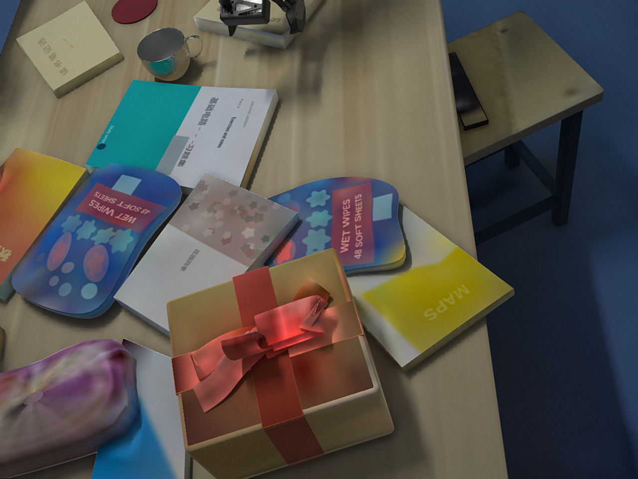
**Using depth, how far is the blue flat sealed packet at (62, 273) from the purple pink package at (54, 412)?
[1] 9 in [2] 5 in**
[1] 9 in

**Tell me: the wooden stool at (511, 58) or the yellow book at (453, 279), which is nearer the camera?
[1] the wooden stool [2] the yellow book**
[2] the yellow book

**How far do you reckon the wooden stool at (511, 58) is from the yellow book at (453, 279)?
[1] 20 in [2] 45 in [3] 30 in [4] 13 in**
[3] 30 in

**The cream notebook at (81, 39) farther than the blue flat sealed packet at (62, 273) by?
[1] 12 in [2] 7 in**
[1] 12 in

